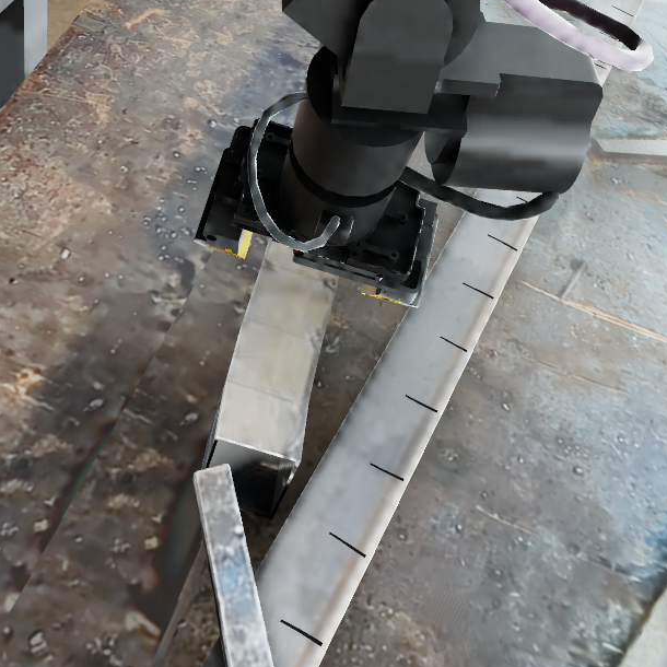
I'd like to know how much farther the grey rectangular beam at (383,446) is than the spot at pixel (538,161) from where the camera is. Roughly is fine. 10 cm
what's the real distance the grey rectangular beam at (383,446) to the spot at pixel (538,161)
Roughly is fine. 18 cm
The spot at pixel (476,270) to the spot at pixel (503,161), how far? Roughly is fine. 21 cm
